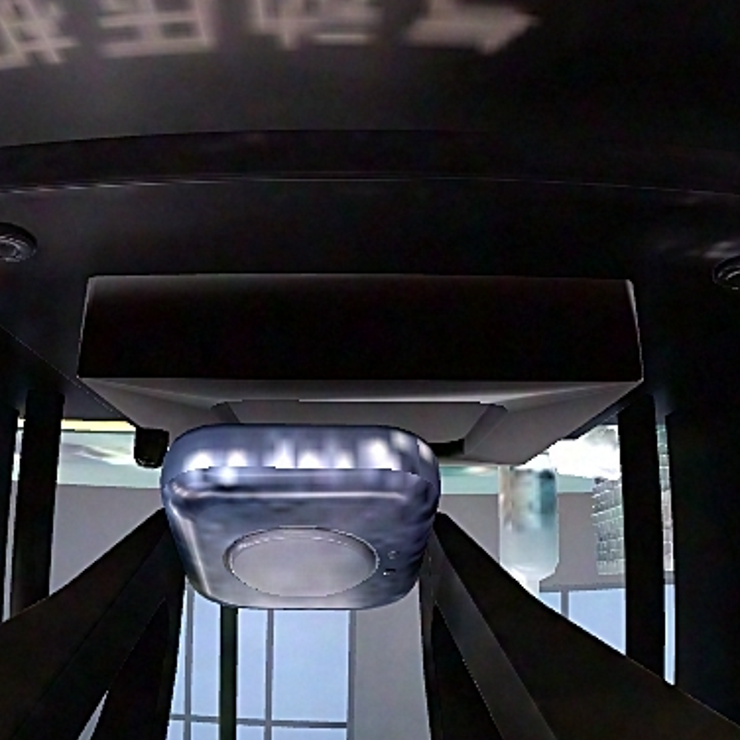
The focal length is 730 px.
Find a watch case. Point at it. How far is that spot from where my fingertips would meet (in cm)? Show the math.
Where the fingertips would meet: at (301, 541), depth ≈ 11.4 cm
Watch case: at (345, 493), depth ≈ 9.2 cm
Ahead = object depth − fingertip depth = 9.2 − 11.4 = -2.2 cm
Right of the fingertips ≈ 0.6 cm
Down from the fingertips ≈ -1.2 cm
Straight-line distance = √(ahead² + right² + down²) = √((-2.2)² + 0.6² + (-1.2)²) = 2.6 cm
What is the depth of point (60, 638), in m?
0.07
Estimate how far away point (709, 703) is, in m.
0.16
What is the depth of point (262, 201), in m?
0.08
